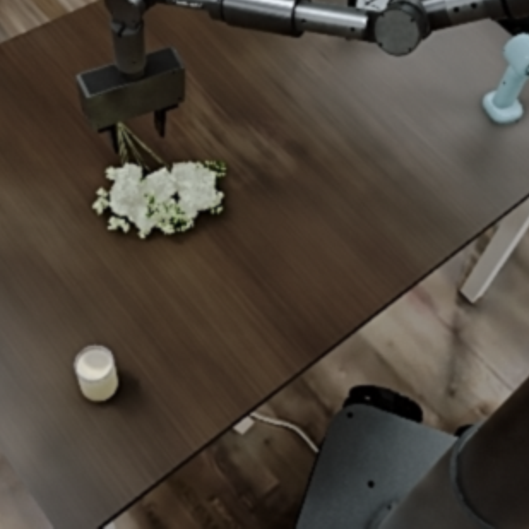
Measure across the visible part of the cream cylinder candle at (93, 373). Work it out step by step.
Physical size ≈ 5.2 cm
Opposite edges: (77, 377), (114, 369)
Apparent size = √((114 - 77)² + (377 - 369)²) = 38 px
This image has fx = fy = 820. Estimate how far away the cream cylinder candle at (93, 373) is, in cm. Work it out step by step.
Distance from the camera = focal length × physical size / apparent size = 820 × 5.2 / 38 = 112.2 cm
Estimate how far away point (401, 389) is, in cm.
203.3
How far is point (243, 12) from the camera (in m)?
1.01
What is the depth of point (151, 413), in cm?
116.9
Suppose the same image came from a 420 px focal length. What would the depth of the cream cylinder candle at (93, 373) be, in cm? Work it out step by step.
Distance from the camera = focal length × physical size / apparent size = 420 × 5.2 / 38 = 57.5 cm
